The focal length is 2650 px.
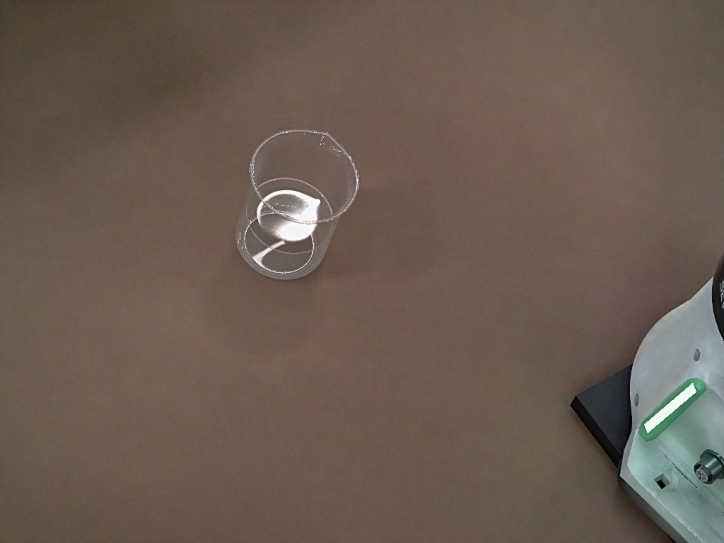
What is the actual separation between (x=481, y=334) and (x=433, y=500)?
0.358 ft

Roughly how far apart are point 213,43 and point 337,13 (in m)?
0.080

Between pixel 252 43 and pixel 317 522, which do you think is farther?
pixel 252 43

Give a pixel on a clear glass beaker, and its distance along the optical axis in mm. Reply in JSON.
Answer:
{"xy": [295, 182], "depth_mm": 1470}

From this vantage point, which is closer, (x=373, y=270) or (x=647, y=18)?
(x=373, y=270)

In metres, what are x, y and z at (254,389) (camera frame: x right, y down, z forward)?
(-0.058, 0.064, 1.432)

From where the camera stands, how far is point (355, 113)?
153.7 cm

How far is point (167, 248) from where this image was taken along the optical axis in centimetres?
146.5

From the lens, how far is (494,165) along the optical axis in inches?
60.64

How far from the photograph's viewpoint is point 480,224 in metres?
1.518

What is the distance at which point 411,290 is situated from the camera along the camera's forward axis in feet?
4.872

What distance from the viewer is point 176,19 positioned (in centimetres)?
154.3

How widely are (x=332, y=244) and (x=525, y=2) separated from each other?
22.1cm

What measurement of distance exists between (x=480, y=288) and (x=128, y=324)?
20.3 cm

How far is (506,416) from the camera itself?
1458mm

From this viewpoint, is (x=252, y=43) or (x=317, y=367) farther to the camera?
(x=252, y=43)

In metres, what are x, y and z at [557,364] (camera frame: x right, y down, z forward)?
(0.109, 0.052, 1.482)

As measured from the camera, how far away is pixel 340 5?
5.165 feet
